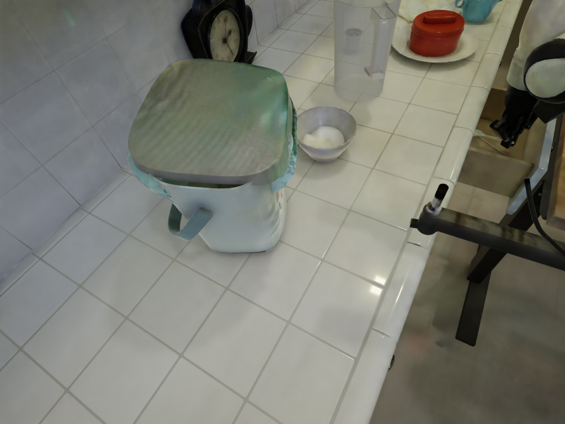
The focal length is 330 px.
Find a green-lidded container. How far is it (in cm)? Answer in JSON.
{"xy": [205, 133], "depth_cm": 38.3}
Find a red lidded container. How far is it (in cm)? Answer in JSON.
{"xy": [432, 25], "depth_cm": 80.8}
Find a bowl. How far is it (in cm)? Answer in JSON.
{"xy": [328, 132], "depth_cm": 67.7}
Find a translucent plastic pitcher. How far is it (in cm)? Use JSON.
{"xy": [371, 40], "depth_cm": 64.7}
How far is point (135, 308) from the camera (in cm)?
51.1
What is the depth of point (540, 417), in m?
1.129
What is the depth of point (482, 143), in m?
0.910
